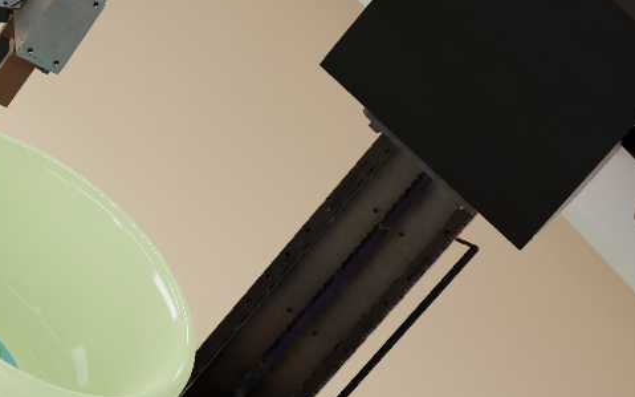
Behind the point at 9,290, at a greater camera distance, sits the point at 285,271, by 0.81 metres.
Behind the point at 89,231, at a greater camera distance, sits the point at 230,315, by 0.86 metres.
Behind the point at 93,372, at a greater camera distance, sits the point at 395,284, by 0.79 metres.
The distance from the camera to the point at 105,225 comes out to 3.25 metres.
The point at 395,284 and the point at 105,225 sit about 0.82 metres from each other.
